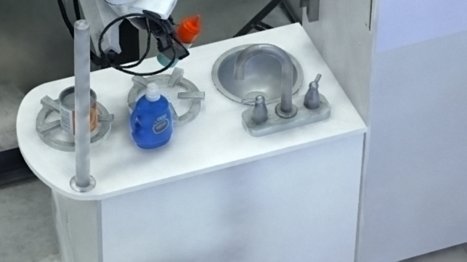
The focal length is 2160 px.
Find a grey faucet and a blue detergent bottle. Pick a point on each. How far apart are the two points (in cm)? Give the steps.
Grey faucet: pixel (259, 49), depth ≈ 369.1 cm
Blue detergent bottle: pixel (153, 125), depth ≈ 369.8 cm
Offset across the image ≈ 22.2 cm
Depth offset = 369.8 − 369.1 = 0.7 cm
Distance = √(offset across the image² + depth offset²) = √(22.2² + 0.7²) = 22.2 cm
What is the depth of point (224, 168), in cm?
373.0
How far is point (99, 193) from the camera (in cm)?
365.9
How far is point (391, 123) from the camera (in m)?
3.806
